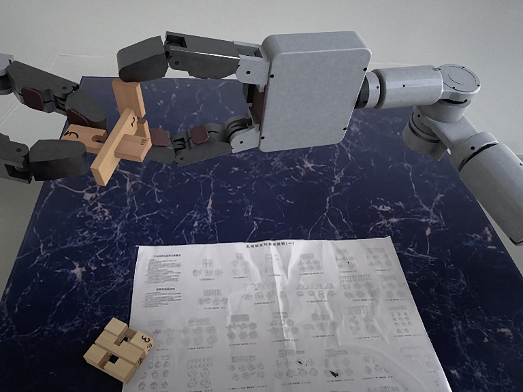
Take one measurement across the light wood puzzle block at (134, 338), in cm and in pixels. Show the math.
Real span ~ 6.7 cm
Edge pixels: (107, 324), (151, 347)
Apparent span = sqrt((151 - 107)**2 + (347 - 324)**2) = 50 px
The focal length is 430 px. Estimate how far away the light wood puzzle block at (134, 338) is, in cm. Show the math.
Distance = focal length * real span / apparent span = 430 * 6.7 / 50 = 57.6 cm
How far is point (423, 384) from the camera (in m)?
0.572
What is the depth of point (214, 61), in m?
0.460
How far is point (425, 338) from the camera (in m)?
0.618
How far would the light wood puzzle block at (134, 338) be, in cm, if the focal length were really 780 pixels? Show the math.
Distance = focal length * real span / apparent span = 780 * 6.7 / 50 = 104.5 cm
